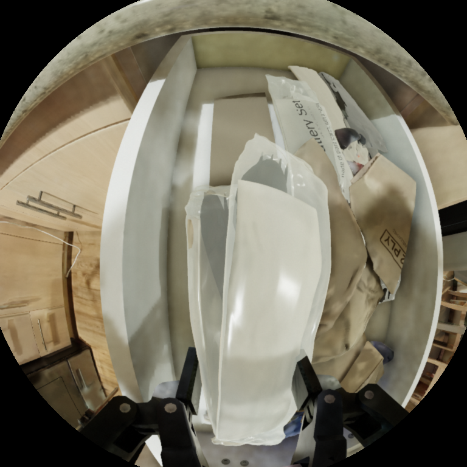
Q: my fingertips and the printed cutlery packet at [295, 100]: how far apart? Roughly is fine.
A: 8in
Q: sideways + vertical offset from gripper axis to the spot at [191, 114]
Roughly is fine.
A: left by 2in / up by 7in
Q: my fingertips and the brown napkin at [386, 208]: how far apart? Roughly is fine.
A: 6in
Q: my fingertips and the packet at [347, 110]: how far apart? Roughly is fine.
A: 9in
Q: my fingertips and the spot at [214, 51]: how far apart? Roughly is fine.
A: 12in
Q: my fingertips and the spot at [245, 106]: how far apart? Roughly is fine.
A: 8in
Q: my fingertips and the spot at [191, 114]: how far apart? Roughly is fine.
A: 8in
